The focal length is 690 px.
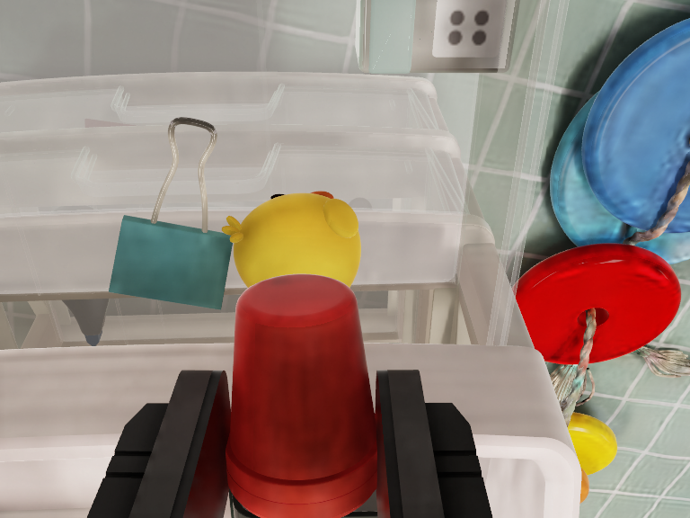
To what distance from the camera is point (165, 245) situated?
200 mm

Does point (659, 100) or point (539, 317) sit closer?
point (659, 100)

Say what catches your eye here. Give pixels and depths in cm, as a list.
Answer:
- teal binder clip [186,261]: 20.1 cm
- small red cup [296,354]: 10.0 cm

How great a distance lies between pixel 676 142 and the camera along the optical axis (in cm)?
31.8

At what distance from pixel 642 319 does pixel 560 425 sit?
0.852ft

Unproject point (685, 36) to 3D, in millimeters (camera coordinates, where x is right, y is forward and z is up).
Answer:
(142, 291, 93)

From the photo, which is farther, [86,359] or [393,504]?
[86,359]

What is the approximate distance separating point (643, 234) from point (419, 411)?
0.946 ft

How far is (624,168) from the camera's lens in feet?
1.067

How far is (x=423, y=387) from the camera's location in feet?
0.522

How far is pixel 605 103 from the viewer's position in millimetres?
308

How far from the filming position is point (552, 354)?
410 mm

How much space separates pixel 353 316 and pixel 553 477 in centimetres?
7.6

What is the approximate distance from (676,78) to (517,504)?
21.5 cm

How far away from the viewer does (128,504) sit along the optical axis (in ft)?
0.300

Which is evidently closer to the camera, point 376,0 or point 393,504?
point 393,504

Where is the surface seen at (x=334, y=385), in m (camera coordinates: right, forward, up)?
(-0.002, 0.103, -0.019)

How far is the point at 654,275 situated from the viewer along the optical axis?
0.361m
